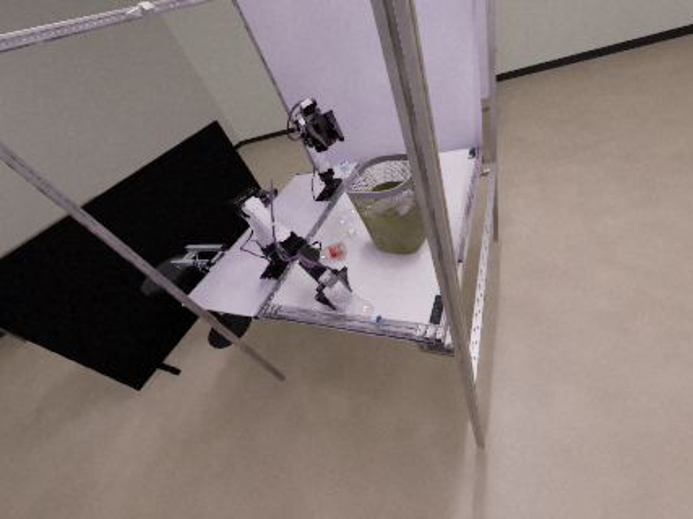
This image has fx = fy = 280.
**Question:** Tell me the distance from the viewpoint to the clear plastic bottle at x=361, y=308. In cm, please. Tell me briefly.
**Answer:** Looks like 89 cm.

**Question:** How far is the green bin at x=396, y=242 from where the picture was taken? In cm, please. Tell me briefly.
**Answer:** About 104 cm.

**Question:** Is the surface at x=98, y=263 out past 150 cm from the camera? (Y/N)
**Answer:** Y

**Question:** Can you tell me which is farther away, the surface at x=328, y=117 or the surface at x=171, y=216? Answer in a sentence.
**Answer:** The surface at x=171, y=216 is the farther one.

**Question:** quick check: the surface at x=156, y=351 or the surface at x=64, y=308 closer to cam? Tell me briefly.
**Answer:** The surface at x=64, y=308, I think.

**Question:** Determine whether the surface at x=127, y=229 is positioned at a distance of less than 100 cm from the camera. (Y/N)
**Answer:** N

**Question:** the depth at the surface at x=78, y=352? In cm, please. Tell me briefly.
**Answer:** Close to 185 cm.

